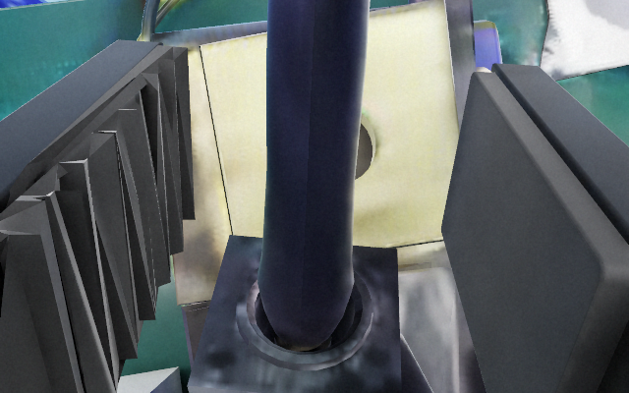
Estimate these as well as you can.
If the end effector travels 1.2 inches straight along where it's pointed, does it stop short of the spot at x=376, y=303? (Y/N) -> N.
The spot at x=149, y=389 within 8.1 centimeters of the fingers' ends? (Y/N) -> N.
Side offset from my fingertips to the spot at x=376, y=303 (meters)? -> Best guess: 0.012 meters to the right.
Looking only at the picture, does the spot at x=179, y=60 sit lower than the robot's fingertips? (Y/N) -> N.
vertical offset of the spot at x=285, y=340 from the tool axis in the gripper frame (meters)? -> It's 0.046 meters down.
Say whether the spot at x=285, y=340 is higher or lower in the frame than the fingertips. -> In the frame, the spot at x=285, y=340 appears lower than the fingertips.
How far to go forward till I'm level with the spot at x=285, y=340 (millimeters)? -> The spot at x=285, y=340 is 6 millimeters ahead.
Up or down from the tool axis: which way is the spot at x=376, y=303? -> It's down in the gripper's frame.
